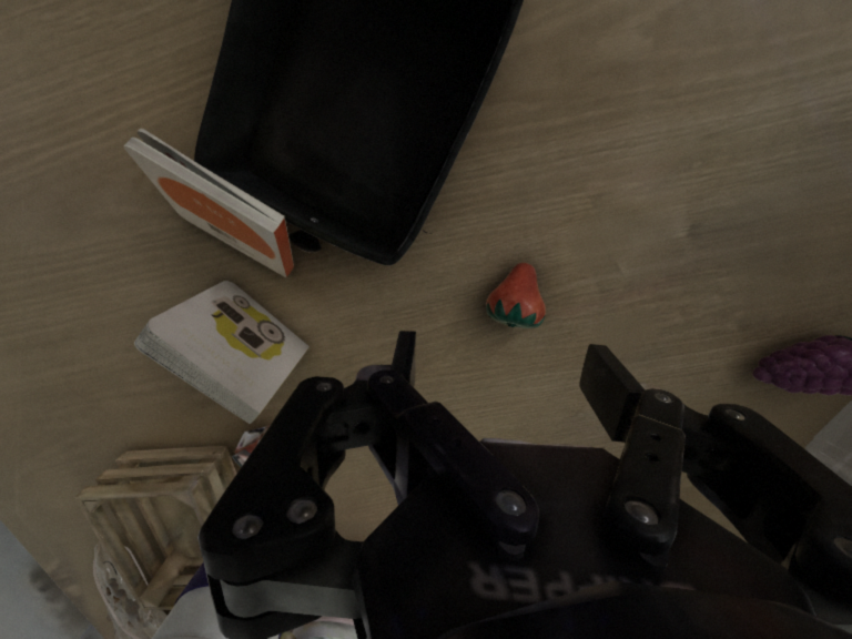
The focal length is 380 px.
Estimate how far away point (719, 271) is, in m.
0.303
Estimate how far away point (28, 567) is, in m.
0.540
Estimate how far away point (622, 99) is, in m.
0.262
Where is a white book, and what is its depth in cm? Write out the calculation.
Location: (216, 352)
Edge pixels: (173, 307), (280, 386)
Size in pixels = sqrt((280 - 173)^2 + (386 - 307)^2) = 133 px
Physical size ≈ 8.9 cm
Distance = focal length * physical size / size in pixels = 380 * 8.9 / 133 = 25.4 cm
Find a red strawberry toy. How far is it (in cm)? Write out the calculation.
Location: (506, 306)
Edge pixels: (515, 266), (515, 327)
Size in pixels = 327 - 266 = 61 px
Physical size ≈ 4.7 cm
Distance = focal length * physical size / size in pixels = 380 * 4.7 / 61 = 29.3 cm
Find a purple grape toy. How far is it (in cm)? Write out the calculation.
Location: (820, 364)
Edge pixels: (802, 341), (802, 391)
Size in pixels = 391 - 341 = 50 px
Physical size ≈ 4.0 cm
Distance = focal length * physical size / size in pixels = 380 * 4.0 / 50 = 30.4 cm
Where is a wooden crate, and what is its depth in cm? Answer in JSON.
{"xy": [202, 479], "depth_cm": 35.4}
